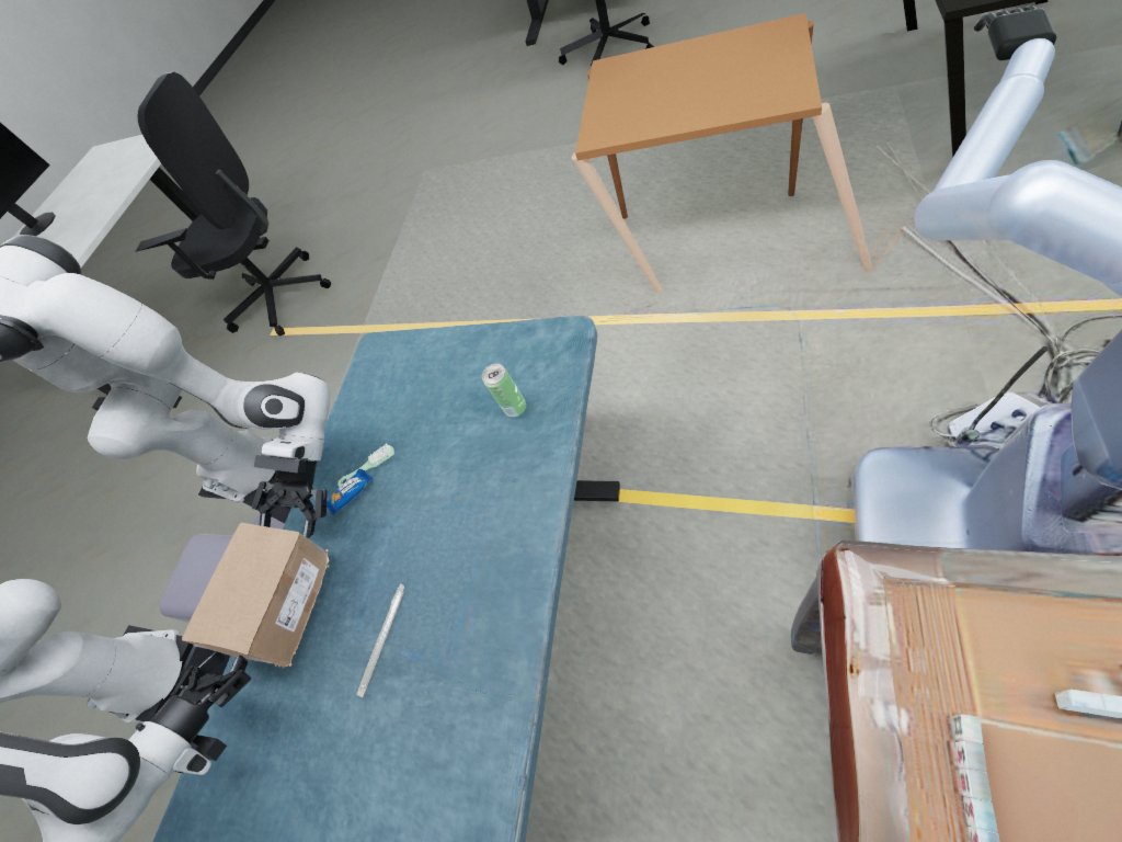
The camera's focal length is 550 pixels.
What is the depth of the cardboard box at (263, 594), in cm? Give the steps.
True size: about 20.2 cm
Edge pixels: (212, 575), (310, 612)
Apparent size = sqrt((310 - 212)^2 + (612 - 575)^2) = 105 px
Distance = focal length * true size / apparent size = 550 * 20.2 / 105 = 105.8 cm
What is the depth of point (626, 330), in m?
2.33
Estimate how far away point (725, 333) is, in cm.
218.1
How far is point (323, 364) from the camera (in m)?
2.75
